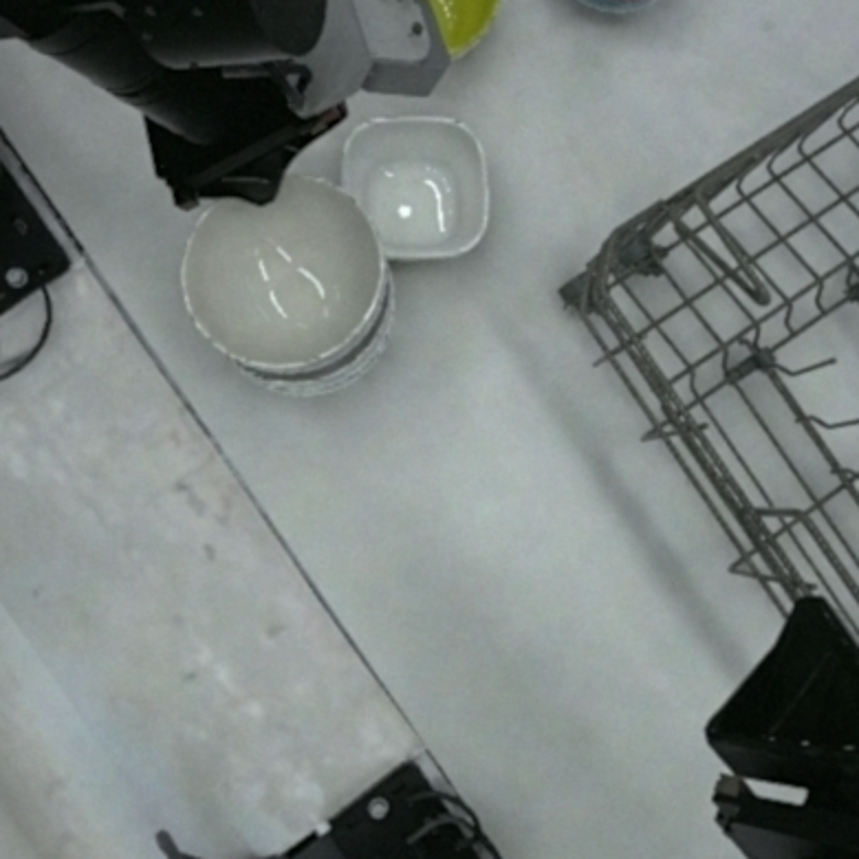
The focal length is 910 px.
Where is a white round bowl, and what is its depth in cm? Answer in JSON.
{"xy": [276, 305], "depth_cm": 57.6}
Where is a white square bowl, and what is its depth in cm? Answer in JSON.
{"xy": [419, 157], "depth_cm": 66.6}
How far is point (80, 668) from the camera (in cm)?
60.0
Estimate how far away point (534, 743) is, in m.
0.63
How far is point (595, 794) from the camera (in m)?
0.63
